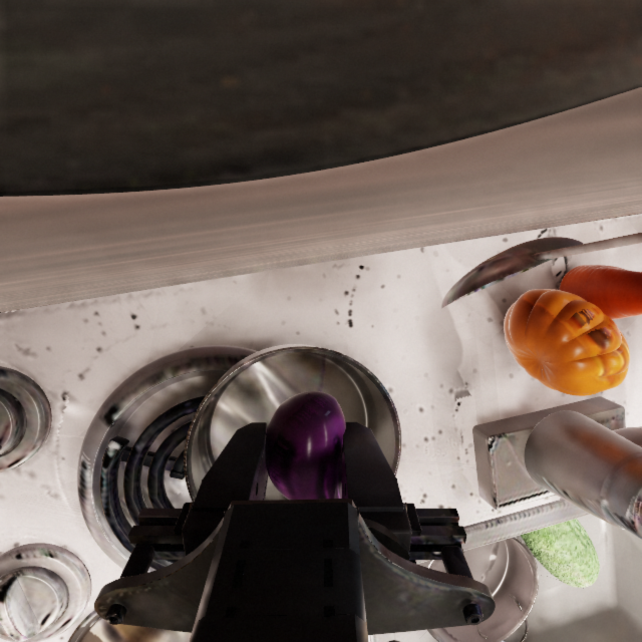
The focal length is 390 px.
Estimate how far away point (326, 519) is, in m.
0.083
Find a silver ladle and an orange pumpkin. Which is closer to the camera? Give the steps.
Silver ladle: pixel (534, 254), depth ≈ 13.2 cm
Orange pumpkin: pixel (561, 342), depth ≈ 18.1 cm
Comparison: 13.2 < 18.1
Closer to the camera: silver ladle
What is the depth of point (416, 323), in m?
0.221
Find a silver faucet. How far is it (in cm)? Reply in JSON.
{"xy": [591, 444], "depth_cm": 19.1}
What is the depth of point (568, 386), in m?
0.186
